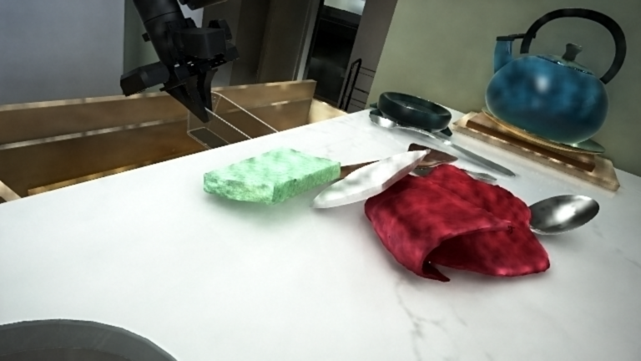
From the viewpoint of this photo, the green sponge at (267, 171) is 310 millimetres away.
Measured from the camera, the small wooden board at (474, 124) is 714 millimetres away.
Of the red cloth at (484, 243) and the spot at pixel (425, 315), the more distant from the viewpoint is the red cloth at (484, 243).
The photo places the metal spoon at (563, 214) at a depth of 415 millimetres.
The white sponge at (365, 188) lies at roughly 294 millimetres from the camera.
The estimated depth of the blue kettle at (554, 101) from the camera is 631 millimetres.
